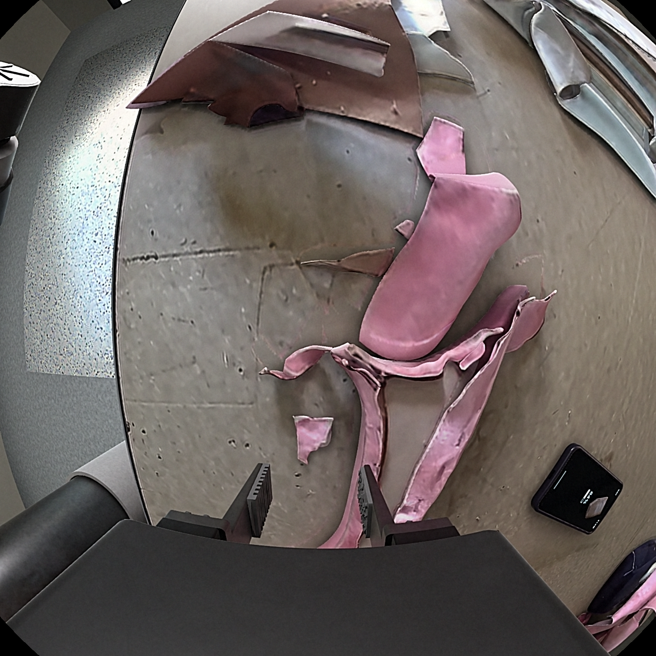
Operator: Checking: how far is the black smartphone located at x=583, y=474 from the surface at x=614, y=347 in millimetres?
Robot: Somewhere around 145 mm.
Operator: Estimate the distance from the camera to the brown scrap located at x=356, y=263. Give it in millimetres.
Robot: 221 mm from the camera.
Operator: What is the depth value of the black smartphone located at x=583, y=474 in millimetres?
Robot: About 219 mm.
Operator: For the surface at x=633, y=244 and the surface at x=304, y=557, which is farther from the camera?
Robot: I'd go with the surface at x=633, y=244.
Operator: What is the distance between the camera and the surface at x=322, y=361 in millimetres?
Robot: About 226 mm from the camera.
